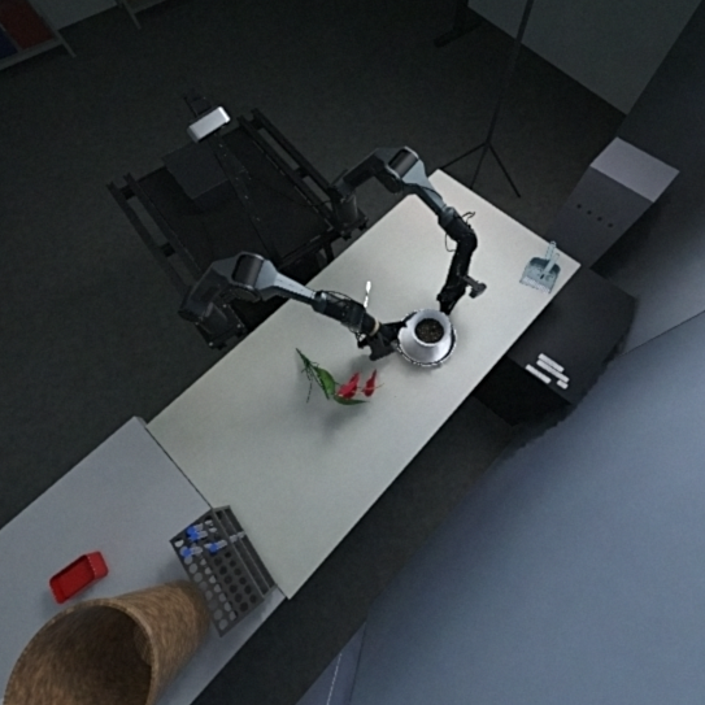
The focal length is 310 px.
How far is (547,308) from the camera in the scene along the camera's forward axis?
1.18m

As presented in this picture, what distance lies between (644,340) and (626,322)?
139 millimetres

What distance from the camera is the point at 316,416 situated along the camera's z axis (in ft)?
3.10

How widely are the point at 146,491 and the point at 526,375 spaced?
1321 mm

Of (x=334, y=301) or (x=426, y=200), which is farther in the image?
(x=426, y=200)

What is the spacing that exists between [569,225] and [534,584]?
1493mm

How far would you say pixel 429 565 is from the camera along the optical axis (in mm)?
1060

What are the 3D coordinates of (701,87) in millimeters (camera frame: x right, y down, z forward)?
(1472, -1090, 1223)

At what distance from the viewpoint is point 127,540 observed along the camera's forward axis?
34.60 inches

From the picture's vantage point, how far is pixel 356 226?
1.18 metres

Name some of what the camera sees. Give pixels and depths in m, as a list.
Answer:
- red box (64, 582): 0.837 m
- tall grey box (610, 194): 1.158 m
- brown basket (87, 704): 0.631 m
- red flower (347, 391): 0.820 m
- test tube rack (248, 590): 0.780 m

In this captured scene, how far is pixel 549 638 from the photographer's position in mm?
367

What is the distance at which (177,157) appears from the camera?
53.30 inches

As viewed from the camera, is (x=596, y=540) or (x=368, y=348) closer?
(x=596, y=540)

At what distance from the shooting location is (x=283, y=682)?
126.2 centimetres

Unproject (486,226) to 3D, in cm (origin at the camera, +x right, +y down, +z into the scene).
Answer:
(51.9, -45.6, 114.0)

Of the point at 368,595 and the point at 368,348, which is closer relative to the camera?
the point at 368,348

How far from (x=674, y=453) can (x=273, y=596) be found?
944mm
